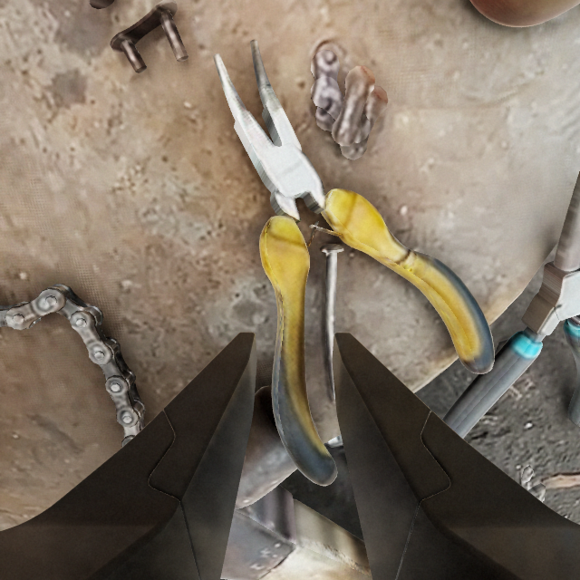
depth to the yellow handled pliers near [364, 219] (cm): 11
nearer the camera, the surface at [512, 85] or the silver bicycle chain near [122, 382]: surface at [512, 85]
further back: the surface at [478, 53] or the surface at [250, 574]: surface at [250, 574]
